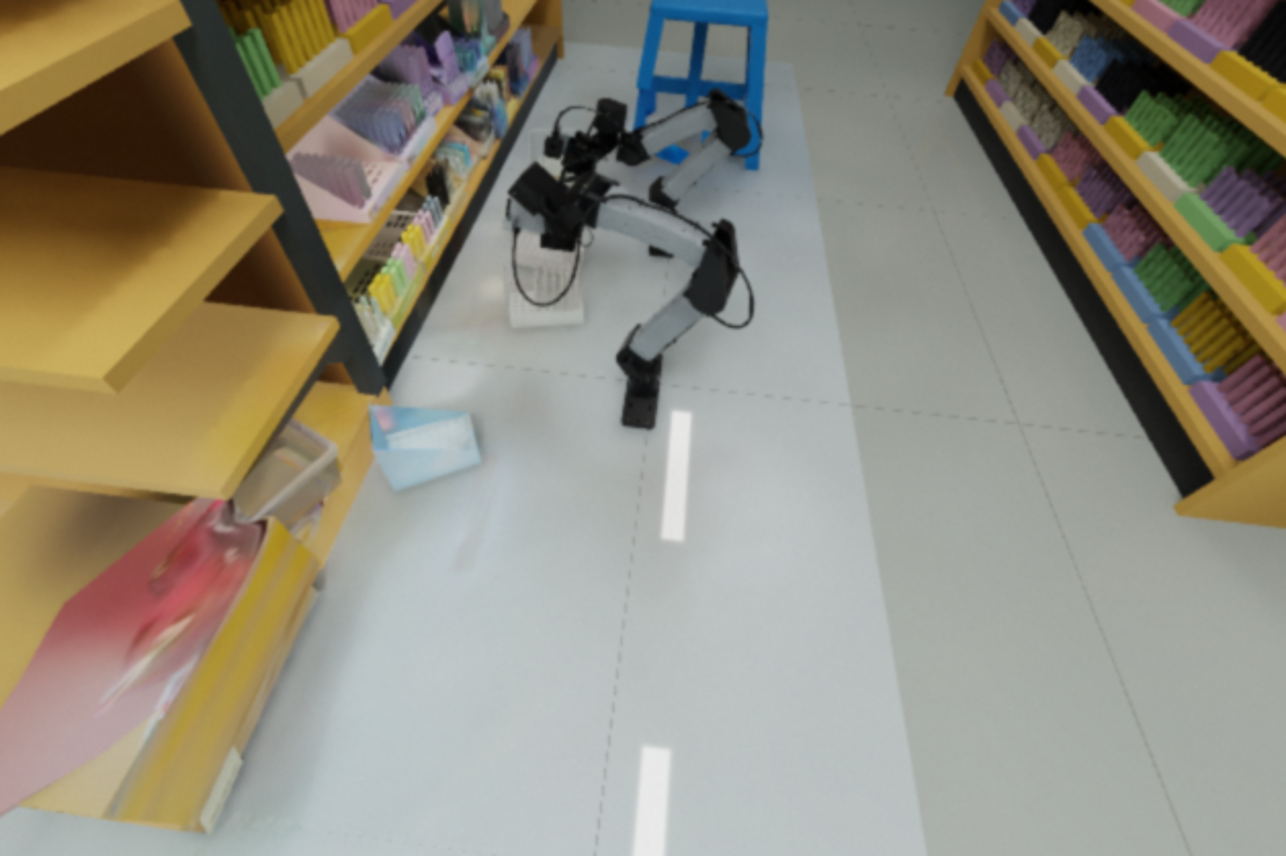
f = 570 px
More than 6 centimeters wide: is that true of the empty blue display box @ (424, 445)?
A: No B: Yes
B: Yes
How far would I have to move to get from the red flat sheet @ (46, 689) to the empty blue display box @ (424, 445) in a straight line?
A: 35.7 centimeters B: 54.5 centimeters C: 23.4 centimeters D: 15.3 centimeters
B: 54.5 centimeters
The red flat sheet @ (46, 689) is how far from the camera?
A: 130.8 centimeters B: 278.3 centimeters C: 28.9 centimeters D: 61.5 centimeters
D: 61.5 centimeters
